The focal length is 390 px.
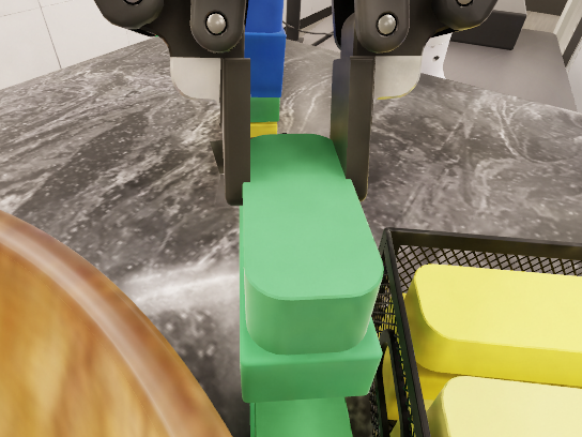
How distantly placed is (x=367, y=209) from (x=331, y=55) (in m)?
0.264

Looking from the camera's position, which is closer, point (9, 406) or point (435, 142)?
point (9, 406)

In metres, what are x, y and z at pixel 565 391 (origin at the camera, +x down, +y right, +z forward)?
(0.045, 0.072, 0.110)

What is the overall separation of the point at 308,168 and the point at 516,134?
291 mm

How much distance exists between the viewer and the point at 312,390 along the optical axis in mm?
96

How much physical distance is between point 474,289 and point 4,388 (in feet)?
0.467

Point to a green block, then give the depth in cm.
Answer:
(324,284), 7.6 cm

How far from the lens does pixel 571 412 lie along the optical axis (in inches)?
4.20

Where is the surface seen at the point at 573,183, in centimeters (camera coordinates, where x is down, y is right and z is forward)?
(-2.5, 19.7, 28.0)

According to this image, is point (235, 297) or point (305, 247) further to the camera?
point (235, 297)

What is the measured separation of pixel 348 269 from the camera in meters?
0.079

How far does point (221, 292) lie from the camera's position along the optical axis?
19.7cm

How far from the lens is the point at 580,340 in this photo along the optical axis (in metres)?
0.121

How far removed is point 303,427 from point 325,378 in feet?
0.124

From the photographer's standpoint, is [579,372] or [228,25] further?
[579,372]

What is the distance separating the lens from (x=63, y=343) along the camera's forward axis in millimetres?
90

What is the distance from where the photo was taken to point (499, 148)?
308 millimetres

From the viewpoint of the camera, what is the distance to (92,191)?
24.7 centimetres
